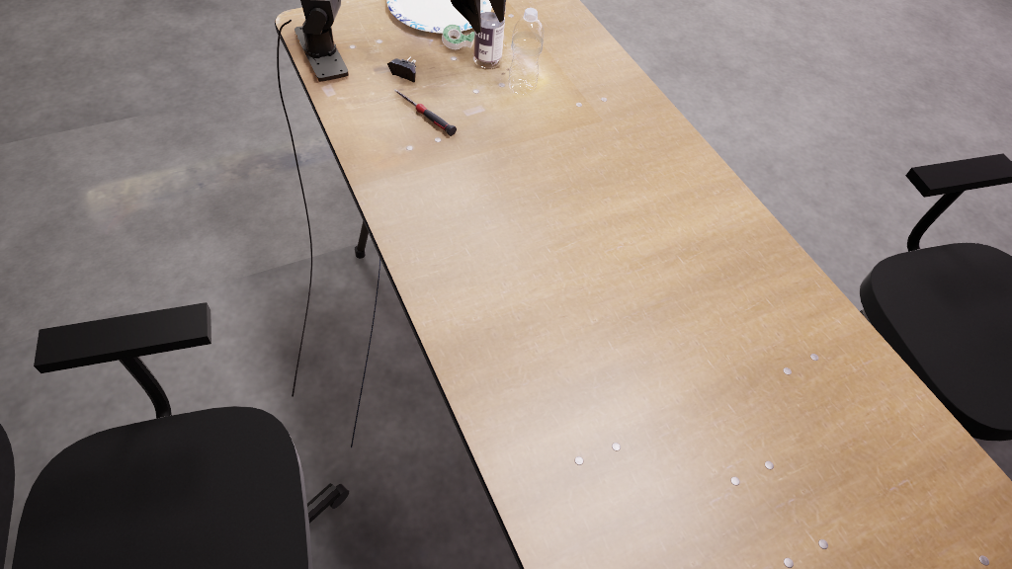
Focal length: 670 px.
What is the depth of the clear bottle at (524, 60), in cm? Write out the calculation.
Physical size ≈ 16.5 cm
Opposite edges: (521, 94), (529, 20)
Size in the image = √((529 − 521)² + (94 − 20)²) = 74 px
Depth = focal length × physical size / size in the image = 670 × 16.5 / 74 = 149.4 cm
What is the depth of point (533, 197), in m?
1.30
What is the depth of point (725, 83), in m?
2.80
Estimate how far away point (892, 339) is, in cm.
152.0
